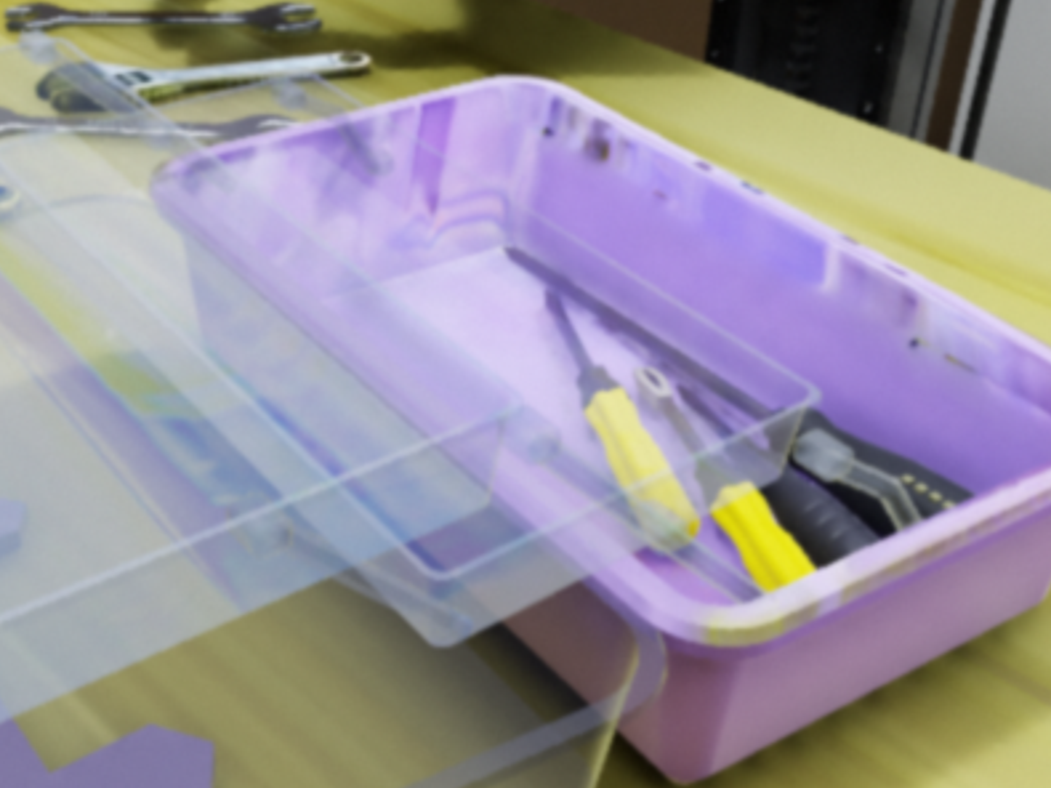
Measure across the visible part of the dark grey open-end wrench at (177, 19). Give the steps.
Physical span ≈ 15.0 cm
Edge pixels: (23, 19), (321, 19)
Apparent span = 321 - 23 = 298 px
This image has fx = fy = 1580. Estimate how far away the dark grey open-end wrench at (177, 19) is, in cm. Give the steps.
Depth = focal length · physical span / apparent span = 1580 · 15.0 / 298 = 79.5 cm
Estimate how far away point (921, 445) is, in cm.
46.1
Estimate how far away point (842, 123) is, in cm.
70.5
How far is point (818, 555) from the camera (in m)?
0.44
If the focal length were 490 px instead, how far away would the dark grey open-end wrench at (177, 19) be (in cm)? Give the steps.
Depth = focal length · physical span / apparent span = 490 · 15.0 / 298 = 24.7 cm
